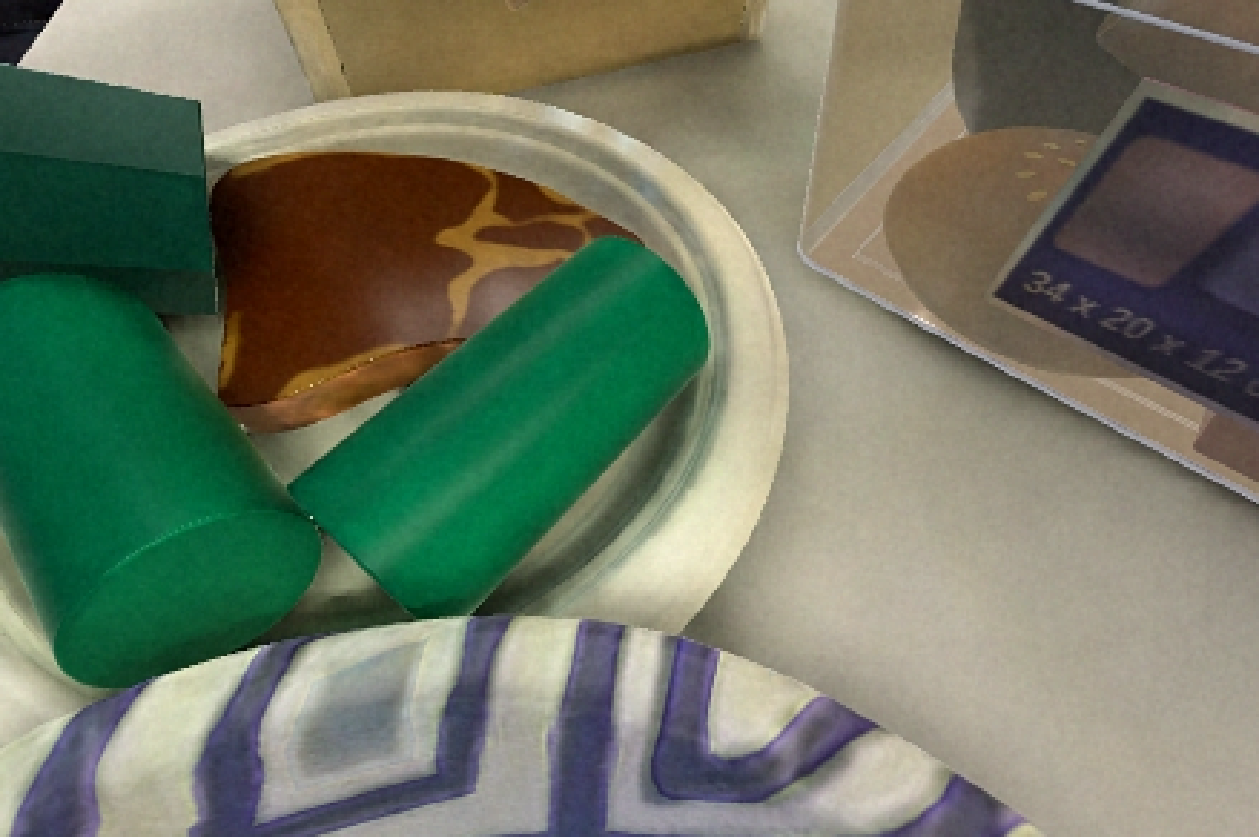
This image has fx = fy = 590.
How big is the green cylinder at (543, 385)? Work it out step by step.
Actual span ≈ 5.8 cm
Edge pixels: (361, 567), (665, 264)
Span in the image = √((665 - 361)² + (567 - 264)²) = 429 px
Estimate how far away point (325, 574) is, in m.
0.093
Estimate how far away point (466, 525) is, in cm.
7.1
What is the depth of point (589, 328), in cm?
8.2
